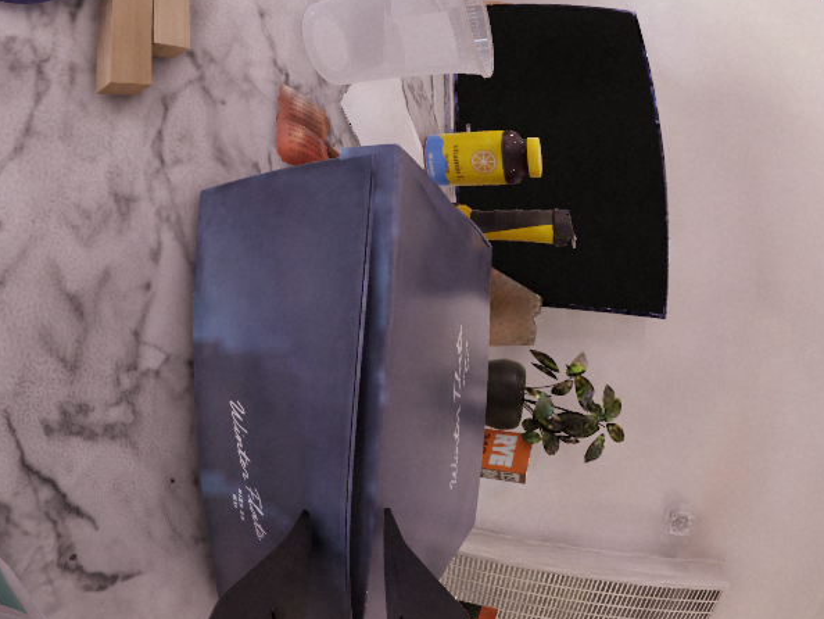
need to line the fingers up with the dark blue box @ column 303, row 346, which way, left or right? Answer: left
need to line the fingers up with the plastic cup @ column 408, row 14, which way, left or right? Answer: right
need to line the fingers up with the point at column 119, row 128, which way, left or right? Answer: left
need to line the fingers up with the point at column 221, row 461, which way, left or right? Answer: left
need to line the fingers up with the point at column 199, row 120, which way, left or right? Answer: left
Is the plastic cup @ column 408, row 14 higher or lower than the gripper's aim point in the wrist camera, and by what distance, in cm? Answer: up by 30.9cm
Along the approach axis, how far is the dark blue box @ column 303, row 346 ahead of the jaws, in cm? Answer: 0.7cm
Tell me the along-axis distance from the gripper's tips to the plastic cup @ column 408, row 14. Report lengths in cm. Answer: 9.2cm
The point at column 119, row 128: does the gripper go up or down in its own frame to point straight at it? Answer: up
